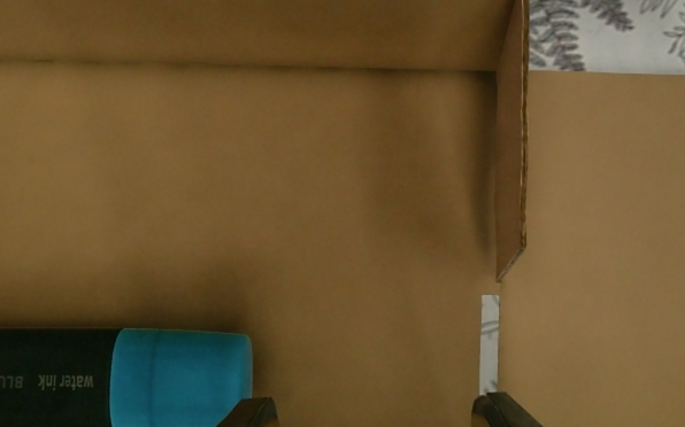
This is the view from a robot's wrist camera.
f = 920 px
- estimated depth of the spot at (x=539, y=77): 246 mm.
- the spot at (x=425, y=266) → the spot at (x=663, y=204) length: 64 mm.
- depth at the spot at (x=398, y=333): 240 mm.
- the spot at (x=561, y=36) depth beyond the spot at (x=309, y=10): 34 mm.
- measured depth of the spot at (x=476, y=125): 245 mm.
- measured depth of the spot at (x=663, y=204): 239 mm.
